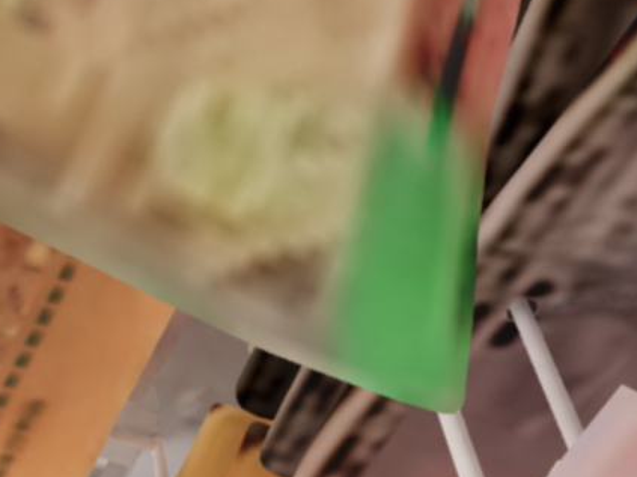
**What's the camera depth reading for the spot at pixel column 85, row 321?**
54.0 cm

**What's the camera depth reading for the spot at pixel column 210, row 209?**
31.9 cm

**What's the camera depth reading for the spot at pixel column 342, row 252?**
32.9 cm

**What's the camera depth reading for the spot at pixel column 86, row 86?**
30.8 cm

